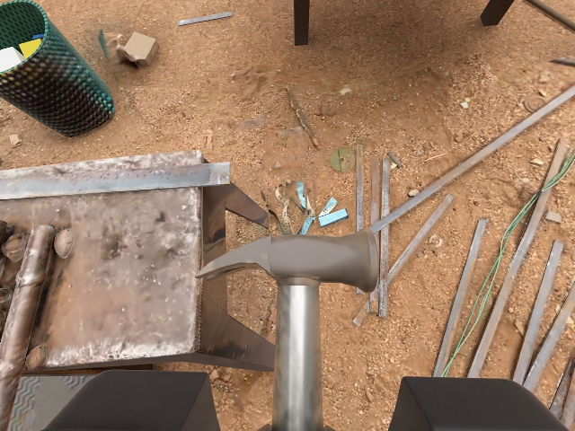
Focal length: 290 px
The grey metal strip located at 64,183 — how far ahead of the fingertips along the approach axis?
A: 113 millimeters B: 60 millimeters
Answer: A
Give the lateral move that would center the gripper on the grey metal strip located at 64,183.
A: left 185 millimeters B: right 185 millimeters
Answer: A
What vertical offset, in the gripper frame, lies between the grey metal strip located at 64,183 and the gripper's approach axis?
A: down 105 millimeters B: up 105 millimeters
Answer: B
